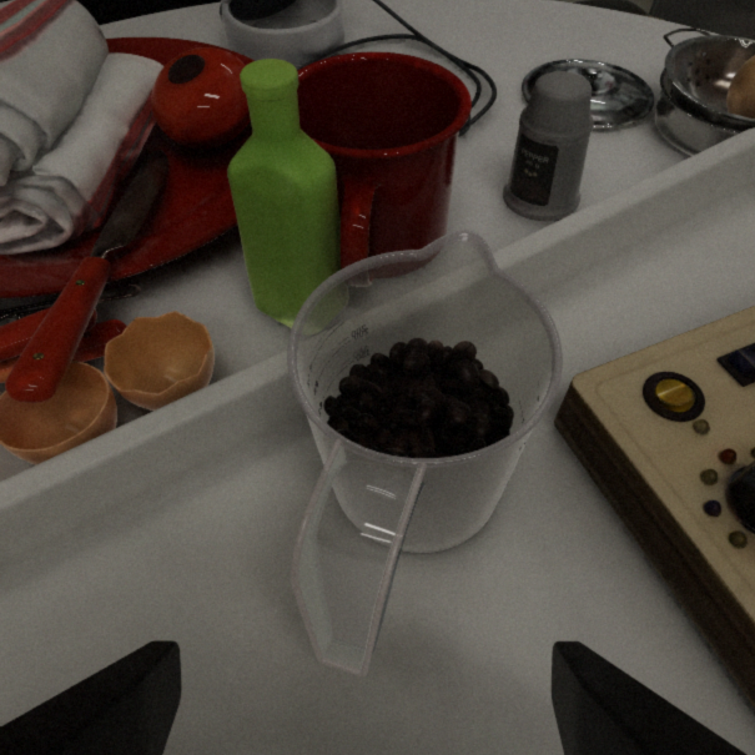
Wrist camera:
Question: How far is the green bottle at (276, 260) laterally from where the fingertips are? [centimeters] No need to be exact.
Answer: Should be 5 cm to the left.

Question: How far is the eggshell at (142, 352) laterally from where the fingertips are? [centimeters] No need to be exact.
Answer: Should be 11 cm to the left.

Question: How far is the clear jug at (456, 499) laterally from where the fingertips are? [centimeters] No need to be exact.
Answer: Should be 2 cm to the right.

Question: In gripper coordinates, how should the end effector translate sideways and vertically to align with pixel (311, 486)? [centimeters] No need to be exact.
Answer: Move the gripper 3 cm to the left and 2 cm down.

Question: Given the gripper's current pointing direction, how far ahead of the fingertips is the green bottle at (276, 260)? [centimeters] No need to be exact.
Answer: Roughly 18 cm.

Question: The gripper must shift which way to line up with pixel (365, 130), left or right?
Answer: My answer: left.

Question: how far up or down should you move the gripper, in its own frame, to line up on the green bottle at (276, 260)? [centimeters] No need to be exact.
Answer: Go 7 cm up.

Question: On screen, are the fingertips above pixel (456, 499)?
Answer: No.

